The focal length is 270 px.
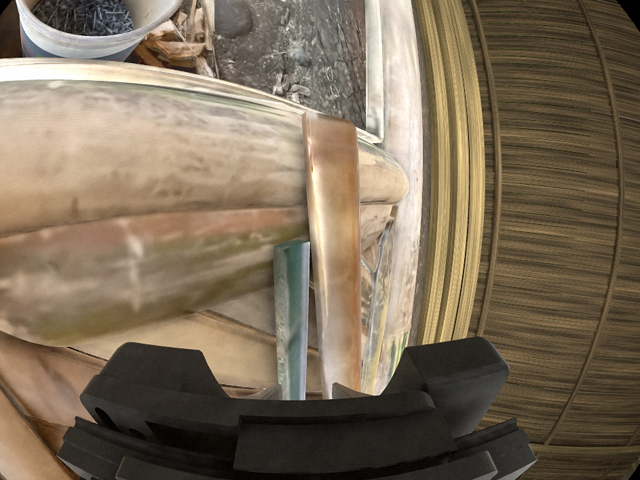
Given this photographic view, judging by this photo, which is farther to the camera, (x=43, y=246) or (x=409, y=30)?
(x=409, y=30)

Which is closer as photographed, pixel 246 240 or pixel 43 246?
pixel 43 246

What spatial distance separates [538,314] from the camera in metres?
1.351

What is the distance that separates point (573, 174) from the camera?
1144 millimetres

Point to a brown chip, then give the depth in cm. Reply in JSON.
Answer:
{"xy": [176, 52], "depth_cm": 17.2}

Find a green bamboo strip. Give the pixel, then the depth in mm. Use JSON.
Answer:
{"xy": [284, 254], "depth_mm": 138}

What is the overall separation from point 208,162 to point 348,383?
182 mm

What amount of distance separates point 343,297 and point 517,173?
181.8 centimetres

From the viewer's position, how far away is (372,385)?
319 millimetres

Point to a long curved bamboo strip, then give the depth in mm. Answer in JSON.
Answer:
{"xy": [343, 310], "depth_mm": 170}

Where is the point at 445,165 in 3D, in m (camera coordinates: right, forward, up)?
(0.551, 1.065, 0.327)

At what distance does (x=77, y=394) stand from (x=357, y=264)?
0.583 ft

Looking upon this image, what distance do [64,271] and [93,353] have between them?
4.4 centimetres

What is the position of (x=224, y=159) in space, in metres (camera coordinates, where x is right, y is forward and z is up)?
(-0.042, 0.111, 0.036)

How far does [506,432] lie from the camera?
0.097 feet

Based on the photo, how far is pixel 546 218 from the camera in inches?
50.95

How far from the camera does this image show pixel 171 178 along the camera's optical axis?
0.095m

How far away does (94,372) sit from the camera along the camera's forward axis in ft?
0.269

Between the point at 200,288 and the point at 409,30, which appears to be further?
the point at 409,30

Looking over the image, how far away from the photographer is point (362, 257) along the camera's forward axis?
0.886ft
